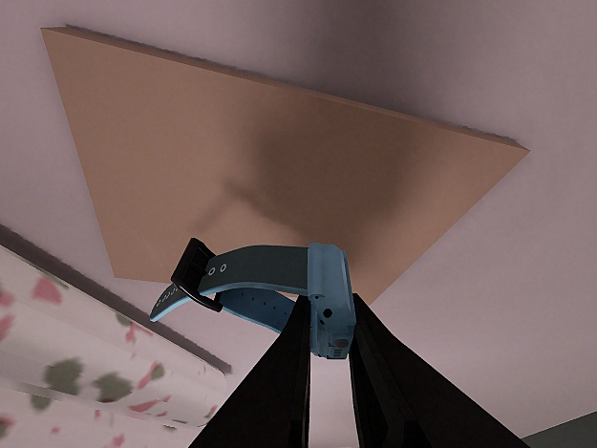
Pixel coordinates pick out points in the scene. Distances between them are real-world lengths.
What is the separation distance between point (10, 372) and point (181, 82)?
0.270 metres

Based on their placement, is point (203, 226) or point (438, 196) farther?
point (203, 226)

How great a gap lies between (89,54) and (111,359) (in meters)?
0.273

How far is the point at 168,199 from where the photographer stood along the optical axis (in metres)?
0.162

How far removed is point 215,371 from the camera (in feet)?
1.270

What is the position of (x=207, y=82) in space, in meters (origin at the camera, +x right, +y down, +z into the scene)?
(-0.043, -0.068, 0.115)

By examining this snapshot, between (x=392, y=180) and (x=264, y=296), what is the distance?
0.106 meters

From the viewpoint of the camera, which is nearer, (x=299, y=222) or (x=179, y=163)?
(x=179, y=163)

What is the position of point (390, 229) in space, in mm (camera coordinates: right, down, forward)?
(72, 4, 174)

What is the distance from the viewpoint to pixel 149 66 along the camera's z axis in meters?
0.111

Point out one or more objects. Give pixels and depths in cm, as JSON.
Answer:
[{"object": "flat brown slab", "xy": [335, 174], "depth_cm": 14.5}]

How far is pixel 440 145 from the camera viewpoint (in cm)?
13.0

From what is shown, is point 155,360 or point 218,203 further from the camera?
point 155,360

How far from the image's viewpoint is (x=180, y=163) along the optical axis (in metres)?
0.144

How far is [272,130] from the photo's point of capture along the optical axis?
0.128m

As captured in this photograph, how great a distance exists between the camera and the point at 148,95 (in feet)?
0.392

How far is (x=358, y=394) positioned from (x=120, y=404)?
0.314 m

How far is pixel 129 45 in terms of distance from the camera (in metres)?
0.114
